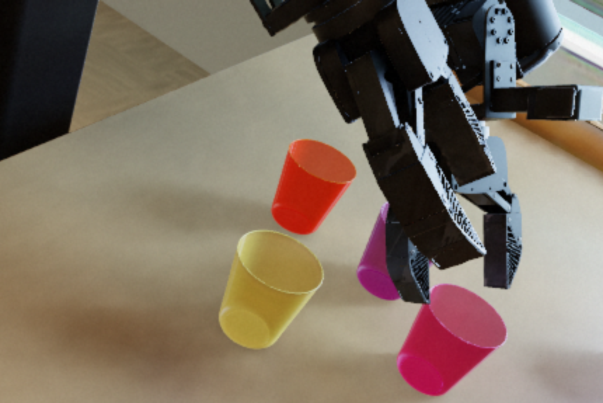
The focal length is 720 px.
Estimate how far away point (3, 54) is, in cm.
76.6
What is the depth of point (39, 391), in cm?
52.7
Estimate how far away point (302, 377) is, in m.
0.63
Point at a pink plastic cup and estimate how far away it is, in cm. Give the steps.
Pixel: (425, 365)
Opposite edges: (427, 395), (477, 295)
Size in pixels = √((477 − 427)² + (395 − 295)²) = 112 px
True size ≈ 10.4 cm
Depth = focal length × true size ÷ size in pixels = 720 × 10.4 ÷ 112 = 66.9 cm
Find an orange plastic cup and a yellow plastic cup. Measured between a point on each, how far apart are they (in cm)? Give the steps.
Orange plastic cup: at (317, 180), depth ≈ 73.3 cm
Yellow plastic cup: at (271, 305), depth ≈ 58.5 cm
Offset across the image ≈ 12.8 cm
Depth offset = 73.3 − 58.5 = 14.8 cm
Distance = √(offset across the image² + depth offset²) = √(12.8² + 14.8²) = 19.6 cm
